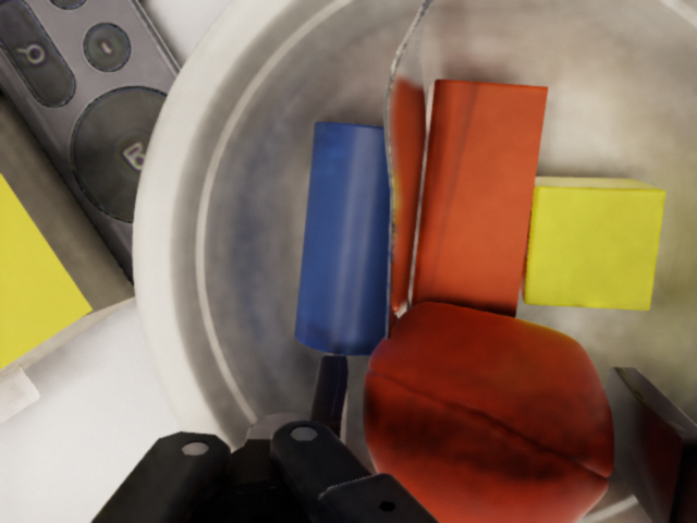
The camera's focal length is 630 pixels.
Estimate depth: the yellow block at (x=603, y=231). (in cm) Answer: Roughly 15.5cm from the viewpoint.
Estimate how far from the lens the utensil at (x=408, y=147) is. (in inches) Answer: 5.3in from the camera.
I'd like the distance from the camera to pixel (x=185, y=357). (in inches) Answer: Depth: 5.4in.
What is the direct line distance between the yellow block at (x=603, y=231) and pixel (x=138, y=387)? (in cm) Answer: Somewhere around 14.6cm.
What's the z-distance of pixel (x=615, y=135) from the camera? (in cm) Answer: Approximately 17.7cm.
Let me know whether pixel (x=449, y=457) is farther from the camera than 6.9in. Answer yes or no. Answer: No
